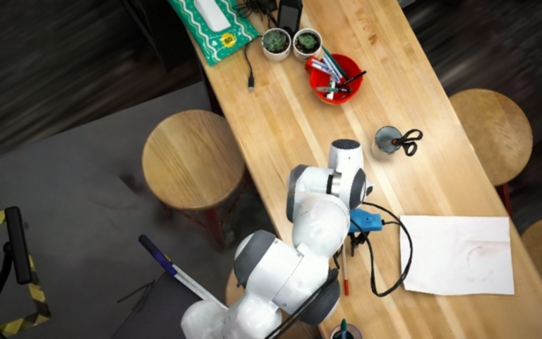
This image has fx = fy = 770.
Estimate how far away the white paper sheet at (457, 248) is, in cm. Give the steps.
Actual size ≈ 21.1 cm
Endpoints: (457, 216), (457, 295)
Size in the image = 295 - 216 = 79 px
Depth = focal length * actual size / size in the image = 770 * 21.1 / 79 = 205.7 cm
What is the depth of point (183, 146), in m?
2.461
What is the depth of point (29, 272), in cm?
168.6
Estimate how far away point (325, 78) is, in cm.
217.5
